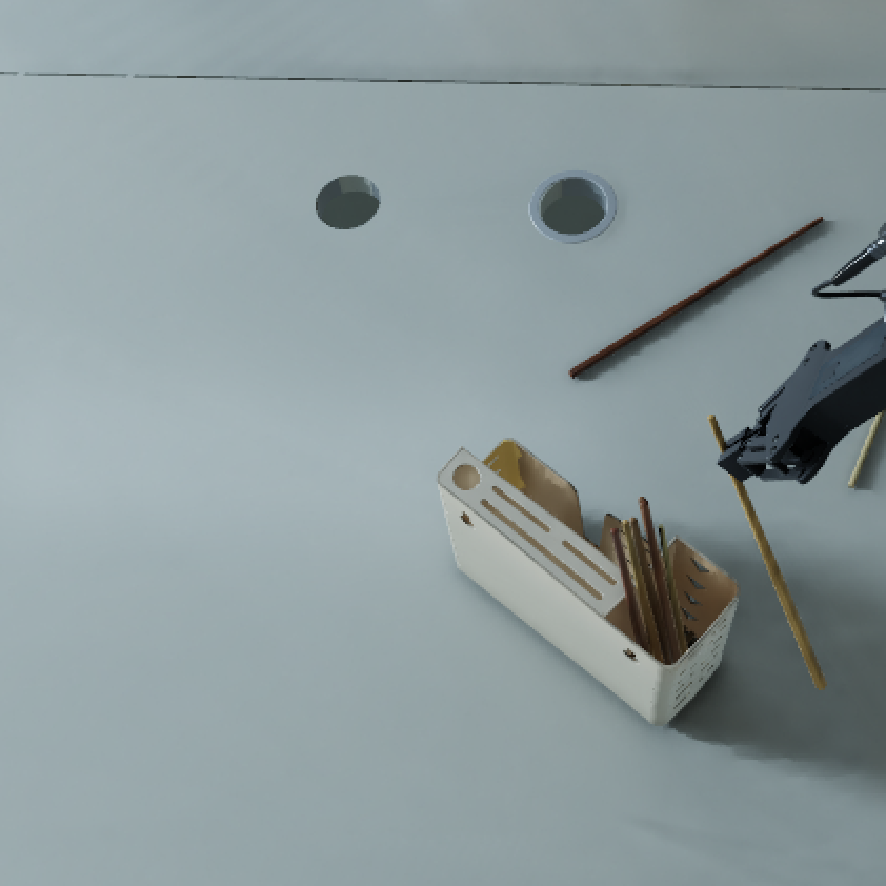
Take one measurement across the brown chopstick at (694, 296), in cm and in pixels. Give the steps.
Physical span: about 25.0 cm
Opposite edges: (570, 375), (822, 217)
Span in the image = sqrt((822 - 570)^2 + (375 - 217)^2) = 297 px
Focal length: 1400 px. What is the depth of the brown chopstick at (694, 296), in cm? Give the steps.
Distance = focal length * physical span / span in the image = 1400 * 25.0 / 297 = 117.8 cm
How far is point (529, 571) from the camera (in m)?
0.951
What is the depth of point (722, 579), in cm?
90.6
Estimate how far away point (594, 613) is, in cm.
90.3
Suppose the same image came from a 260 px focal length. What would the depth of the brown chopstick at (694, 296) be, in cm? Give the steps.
Distance = focal length * physical span / span in the image = 260 * 25.0 / 297 = 21.9 cm
